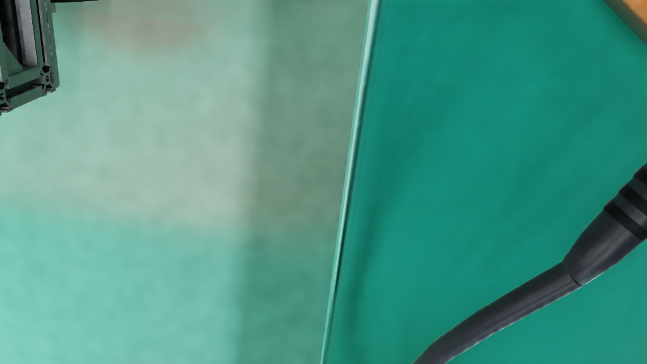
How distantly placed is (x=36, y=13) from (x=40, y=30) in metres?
0.022

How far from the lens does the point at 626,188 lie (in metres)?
0.094

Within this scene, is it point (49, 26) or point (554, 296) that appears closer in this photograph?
point (554, 296)

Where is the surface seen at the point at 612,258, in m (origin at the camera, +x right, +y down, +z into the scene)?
(0.043, 0.011, 0.095)

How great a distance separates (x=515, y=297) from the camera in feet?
0.339

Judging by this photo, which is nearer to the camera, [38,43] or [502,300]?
[502,300]

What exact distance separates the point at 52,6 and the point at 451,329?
796mm

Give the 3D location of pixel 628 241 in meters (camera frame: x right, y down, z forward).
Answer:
(0.045, 0.009, 0.093)

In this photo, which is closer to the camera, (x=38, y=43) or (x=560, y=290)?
(x=560, y=290)

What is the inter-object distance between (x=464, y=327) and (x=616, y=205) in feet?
0.110

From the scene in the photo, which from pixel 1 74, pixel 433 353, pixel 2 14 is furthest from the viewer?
pixel 2 14

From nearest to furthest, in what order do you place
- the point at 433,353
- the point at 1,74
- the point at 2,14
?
the point at 433,353, the point at 1,74, the point at 2,14

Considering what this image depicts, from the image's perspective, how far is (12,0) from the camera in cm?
58.5

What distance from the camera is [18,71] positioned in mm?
565

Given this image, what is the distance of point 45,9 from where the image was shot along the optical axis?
0.607 metres

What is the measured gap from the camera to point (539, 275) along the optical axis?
0.334ft

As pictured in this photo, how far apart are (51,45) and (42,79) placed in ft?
0.122

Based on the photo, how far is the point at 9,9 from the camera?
0.581 m

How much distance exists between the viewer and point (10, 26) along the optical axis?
0.586 metres

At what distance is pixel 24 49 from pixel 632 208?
2.041 ft

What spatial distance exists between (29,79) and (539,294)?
0.582 meters

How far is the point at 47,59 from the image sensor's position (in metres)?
0.614

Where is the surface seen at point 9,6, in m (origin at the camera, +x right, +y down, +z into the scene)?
(-0.289, -0.162, 0.580)
